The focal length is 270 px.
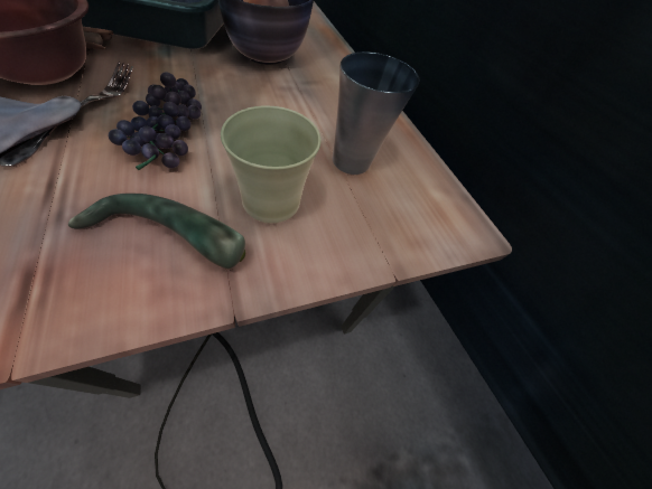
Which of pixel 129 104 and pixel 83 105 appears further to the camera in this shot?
pixel 129 104

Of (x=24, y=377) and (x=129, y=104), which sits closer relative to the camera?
(x=24, y=377)

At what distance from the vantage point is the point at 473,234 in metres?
0.310

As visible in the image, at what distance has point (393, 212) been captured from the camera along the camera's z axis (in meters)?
0.308

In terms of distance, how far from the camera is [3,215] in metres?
0.225

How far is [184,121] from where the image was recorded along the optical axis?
303mm

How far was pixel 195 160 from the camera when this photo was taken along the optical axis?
0.300 m

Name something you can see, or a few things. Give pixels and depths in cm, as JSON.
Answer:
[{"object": "light green cup", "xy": [278, 135], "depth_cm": 25.7}, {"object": "dark purple grapes", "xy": [132, 147], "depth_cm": 26.7}, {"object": "green curved vegetable", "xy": [224, 241], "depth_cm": 21.4}, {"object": "dark grey cup", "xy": [365, 124], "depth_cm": 26.5}, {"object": "reddish brown bowl", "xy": [1, 27], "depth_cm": 32.1}, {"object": "dark purple bowl", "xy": [271, 26], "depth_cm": 37.2}]

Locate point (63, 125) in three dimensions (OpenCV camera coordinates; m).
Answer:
(-0.304, -0.138, 0.295)

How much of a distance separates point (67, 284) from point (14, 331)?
4.2 cm

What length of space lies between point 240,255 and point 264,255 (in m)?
0.031

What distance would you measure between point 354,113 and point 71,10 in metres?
0.408

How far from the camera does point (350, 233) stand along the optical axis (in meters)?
0.281

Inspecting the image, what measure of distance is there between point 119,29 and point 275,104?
29.0cm

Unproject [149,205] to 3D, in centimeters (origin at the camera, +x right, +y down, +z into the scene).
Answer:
(-15.6, -3.4, 23.1)

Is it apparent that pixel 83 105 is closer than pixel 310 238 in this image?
No

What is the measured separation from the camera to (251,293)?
22.8 centimetres

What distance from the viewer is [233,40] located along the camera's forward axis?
40.4 cm
